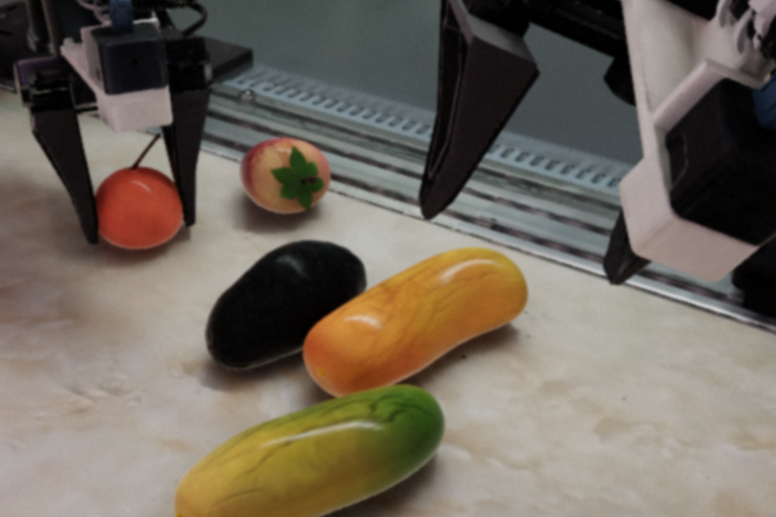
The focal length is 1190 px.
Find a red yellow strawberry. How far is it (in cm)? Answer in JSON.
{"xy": [270, 165], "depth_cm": 68.6}
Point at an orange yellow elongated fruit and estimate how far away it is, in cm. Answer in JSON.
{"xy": [451, 315], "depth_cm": 57.9}
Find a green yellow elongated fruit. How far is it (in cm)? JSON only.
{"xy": [298, 448], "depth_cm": 47.5}
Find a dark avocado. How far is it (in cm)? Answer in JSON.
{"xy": [328, 273], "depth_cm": 58.7}
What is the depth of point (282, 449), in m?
0.474
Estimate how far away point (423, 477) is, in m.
0.520
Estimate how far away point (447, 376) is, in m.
0.582
